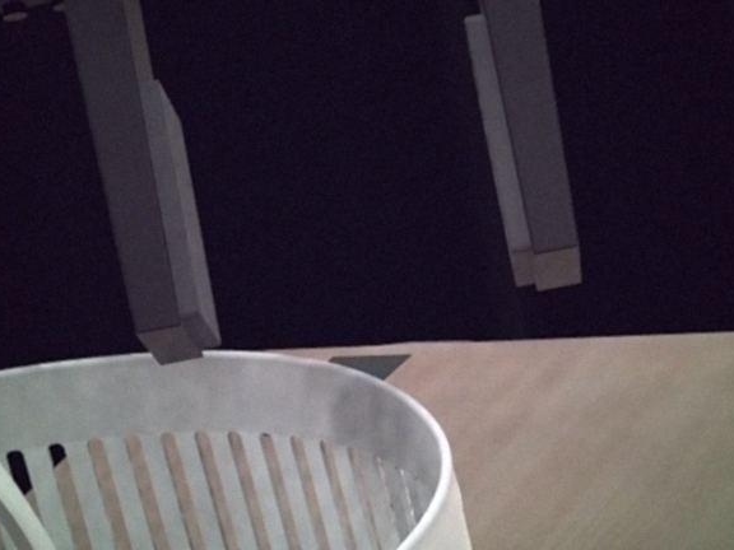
**Question:** Looking at this photo, is point [302, 350] or point [681, 520] farther from where the picture was taken?
[A] point [302, 350]
[B] point [681, 520]
**Answer:** [A]

**Question:** Looking at this photo, is point [565, 208] or point [210, 458] farther from where the picture was taken?
[A] point [565, 208]
[B] point [210, 458]
**Answer:** [B]

**Question:** Looking at this photo, is point [404, 377] or point [3, 1] farther from where the picture was taken?
[A] point [3, 1]
[B] point [404, 377]
**Answer:** [B]

**Question:** How far is point [567, 382] from me, looking through this camera?
[A] 501 mm
[B] 320 mm
[C] 784 mm
**Answer:** [C]

**Question:** In the actual world, point [210, 458] is how far from point [3, 1]?
[A] 434 mm
[B] 249 mm
**Answer:** [B]

